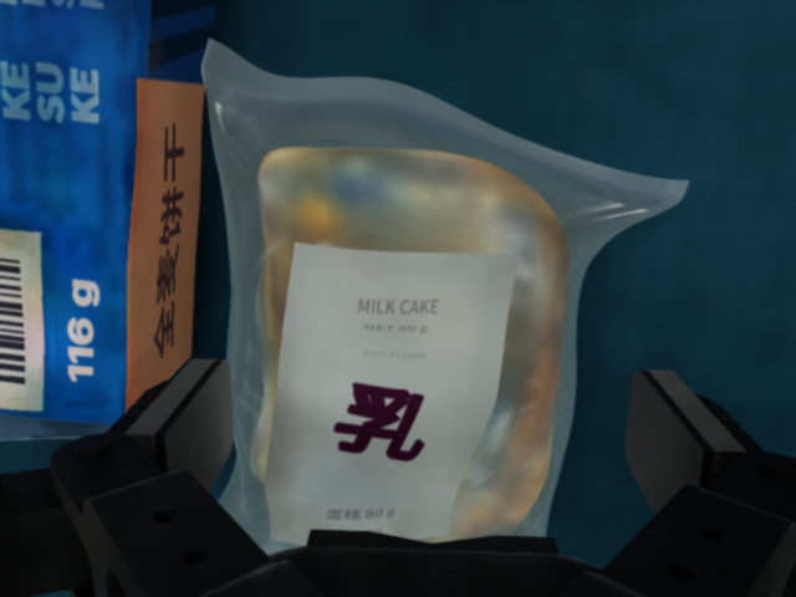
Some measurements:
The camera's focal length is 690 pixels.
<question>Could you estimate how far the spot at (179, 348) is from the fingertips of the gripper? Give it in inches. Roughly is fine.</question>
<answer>3</answer>
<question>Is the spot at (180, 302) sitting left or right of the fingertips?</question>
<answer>left</answer>
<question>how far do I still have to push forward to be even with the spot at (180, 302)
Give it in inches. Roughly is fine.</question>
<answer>1</answer>
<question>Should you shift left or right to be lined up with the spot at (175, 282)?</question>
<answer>left</answer>
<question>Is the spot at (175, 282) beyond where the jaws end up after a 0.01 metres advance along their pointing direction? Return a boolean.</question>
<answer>true</answer>
